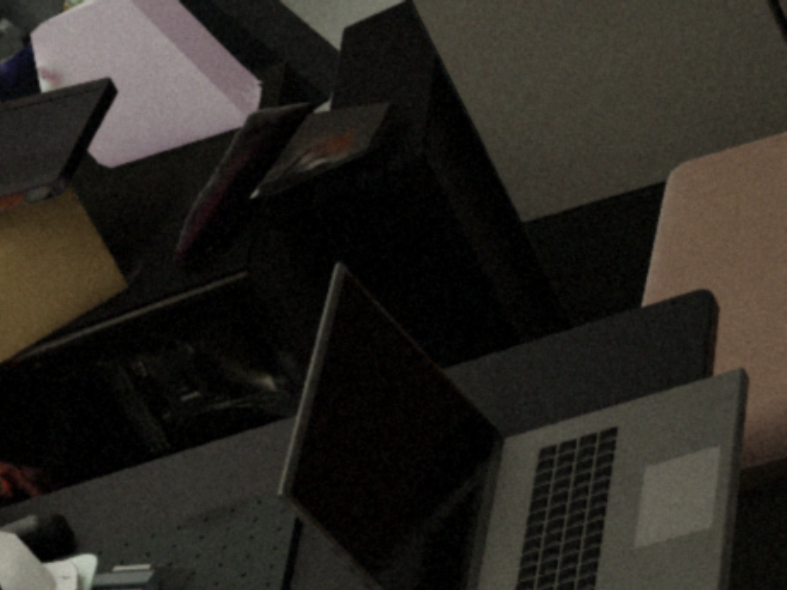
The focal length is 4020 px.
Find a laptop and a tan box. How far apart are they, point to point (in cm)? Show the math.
Laptop: at (452, 510), depth ≈ 312.3 cm
Tan box: at (43, 243), depth ≈ 436.0 cm
Gap across the image ≈ 44.7 cm
Depth gap = 436.0 - 312.3 = 123.7 cm
Distance = √(gap across the image² + depth gap²) = √(44.7² + 123.7²) = 131.5 cm
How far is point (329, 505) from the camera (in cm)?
298.0
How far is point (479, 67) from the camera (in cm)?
437.9
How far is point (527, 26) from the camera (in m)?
4.33
